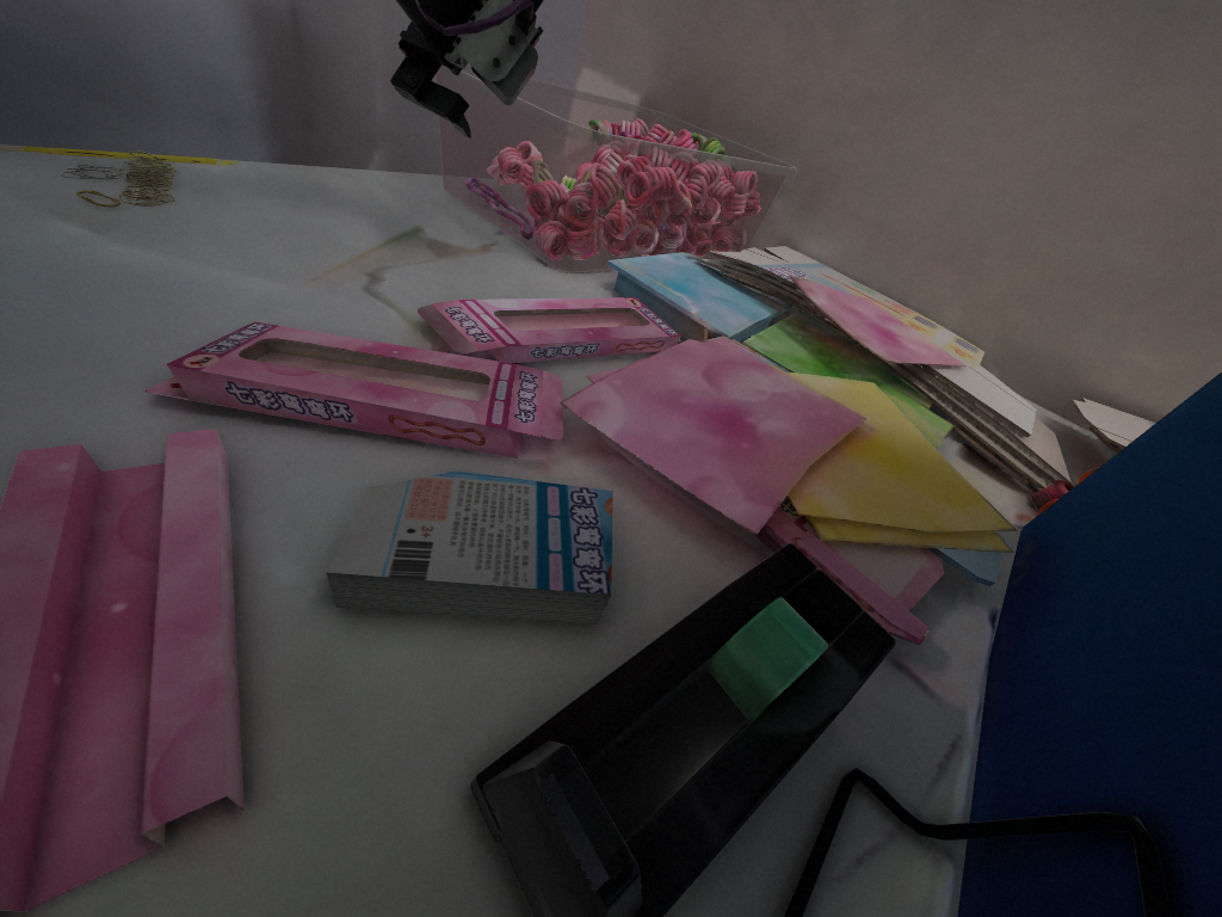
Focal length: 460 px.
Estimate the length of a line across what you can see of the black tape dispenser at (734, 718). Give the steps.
True size ≈ 15.3 cm
Edge pixels: (519, 884), (869, 615)
Size in pixels = √((869 − 519)² + (884 − 615)²) = 441 px
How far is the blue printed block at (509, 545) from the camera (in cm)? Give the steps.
True size ≈ 11.7 cm
Edge pixels: (345, 535), (611, 552)
Size in pixels = √((611 − 345)² + (552 − 535)²) = 267 px
Depth = focal length × true size / size in pixels = 460 × 11.7 / 267 = 20.2 cm
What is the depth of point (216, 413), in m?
0.259
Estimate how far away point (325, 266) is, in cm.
41.1
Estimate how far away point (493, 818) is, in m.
0.148
